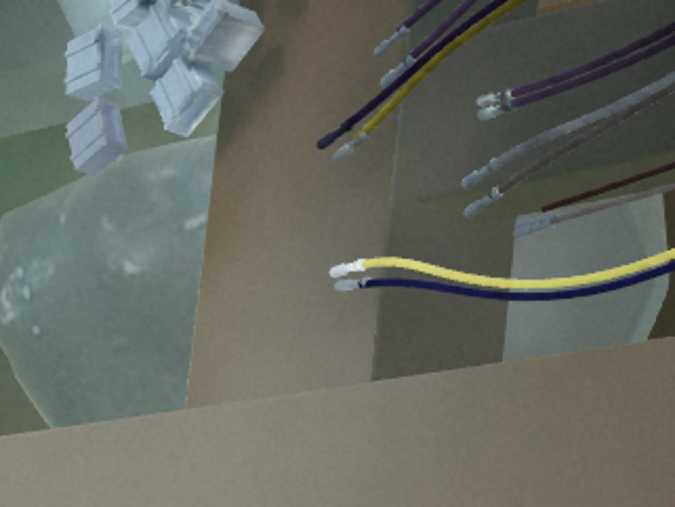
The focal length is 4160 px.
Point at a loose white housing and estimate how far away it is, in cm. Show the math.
Pixel: (217, 45)
Endpoints: (202, 61), (241, 8)
Size in the image = sqrt((241 - 202)^2 + (61 - 8)^2) = 66 px
Physical size: about 1.1 cm
Depth = focal length * physical size / size in the image = 4160 * 1.1 / 66 = 69.3 cm
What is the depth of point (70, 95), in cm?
69.8
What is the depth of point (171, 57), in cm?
68.3
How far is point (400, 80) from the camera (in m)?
0.635
